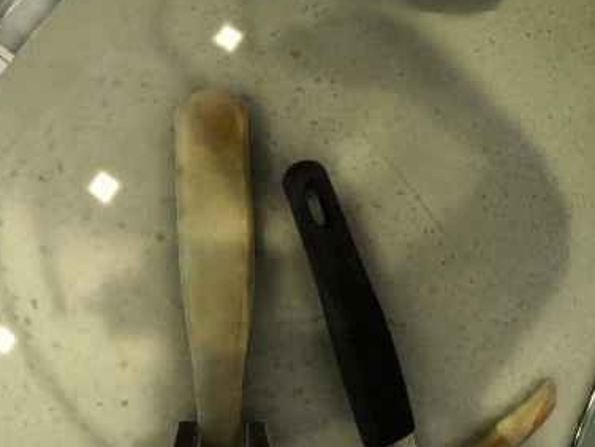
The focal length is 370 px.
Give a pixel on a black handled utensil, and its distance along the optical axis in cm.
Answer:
(355,354), 12.1 cm

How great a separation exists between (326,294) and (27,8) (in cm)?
37.8

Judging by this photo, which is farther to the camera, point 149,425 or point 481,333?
point 481,333

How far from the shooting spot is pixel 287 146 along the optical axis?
0.138 metres

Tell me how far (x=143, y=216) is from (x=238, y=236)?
39mm

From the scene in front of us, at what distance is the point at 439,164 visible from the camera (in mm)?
153

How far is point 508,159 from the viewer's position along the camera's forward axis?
16.2 centimetres

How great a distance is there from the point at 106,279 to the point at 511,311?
181 millimetres

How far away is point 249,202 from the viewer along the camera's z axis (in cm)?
11.9

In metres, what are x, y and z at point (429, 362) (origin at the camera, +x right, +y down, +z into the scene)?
(0.059, 0.060, 0.149)

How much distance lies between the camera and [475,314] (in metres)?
0.155

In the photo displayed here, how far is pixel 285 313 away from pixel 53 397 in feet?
0.329

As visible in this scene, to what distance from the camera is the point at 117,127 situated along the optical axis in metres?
0.124

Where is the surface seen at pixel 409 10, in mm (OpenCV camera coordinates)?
(59, -100, 155)

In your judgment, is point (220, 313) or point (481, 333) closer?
point (220, 313)

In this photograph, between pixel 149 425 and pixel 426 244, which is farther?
pixel 426 244

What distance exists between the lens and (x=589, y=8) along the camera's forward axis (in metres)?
0.198

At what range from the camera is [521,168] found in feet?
0.539
